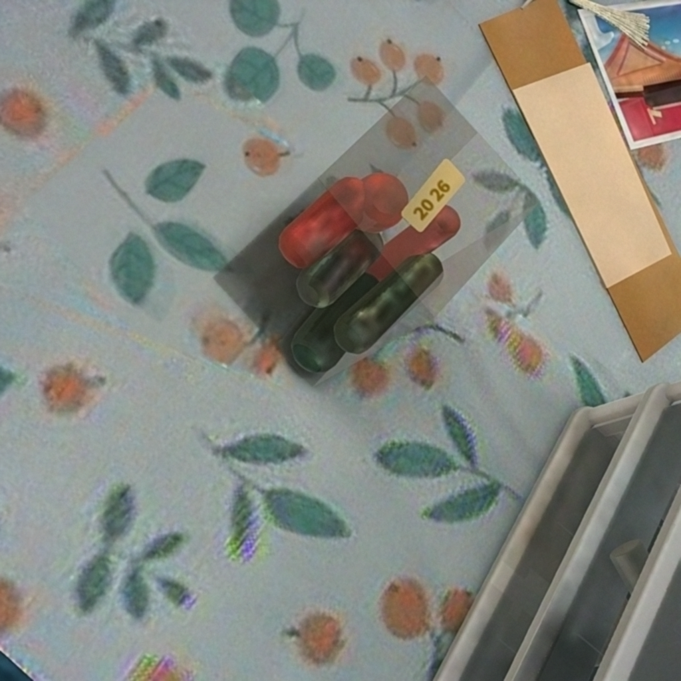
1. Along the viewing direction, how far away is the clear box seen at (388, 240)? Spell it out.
four hundred ninety-nine millimetres
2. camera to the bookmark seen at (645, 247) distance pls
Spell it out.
seven hundred twenty-three millimetres
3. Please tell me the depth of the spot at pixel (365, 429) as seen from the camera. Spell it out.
six hundred seven millimetres
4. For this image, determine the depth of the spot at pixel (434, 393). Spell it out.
six hundred thirty-one millimetres
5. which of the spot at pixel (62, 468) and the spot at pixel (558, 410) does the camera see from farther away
the spot at pixel (558, 410)
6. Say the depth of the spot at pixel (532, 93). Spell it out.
seven hundred twelve millimetres
